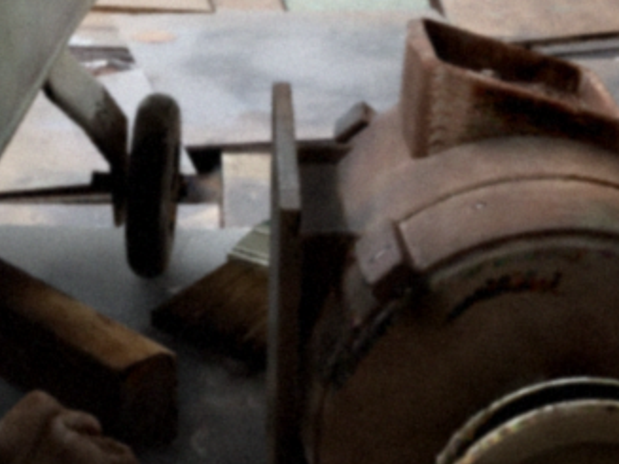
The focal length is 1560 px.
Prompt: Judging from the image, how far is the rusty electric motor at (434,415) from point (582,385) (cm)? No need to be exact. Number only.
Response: 7

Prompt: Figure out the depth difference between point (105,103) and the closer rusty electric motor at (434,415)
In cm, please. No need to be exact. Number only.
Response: 33

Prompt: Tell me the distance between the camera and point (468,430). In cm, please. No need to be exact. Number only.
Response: 52

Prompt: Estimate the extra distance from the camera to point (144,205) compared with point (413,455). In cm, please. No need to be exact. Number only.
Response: 28

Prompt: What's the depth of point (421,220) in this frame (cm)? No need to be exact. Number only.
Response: 57

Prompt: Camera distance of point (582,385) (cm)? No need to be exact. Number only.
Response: 51

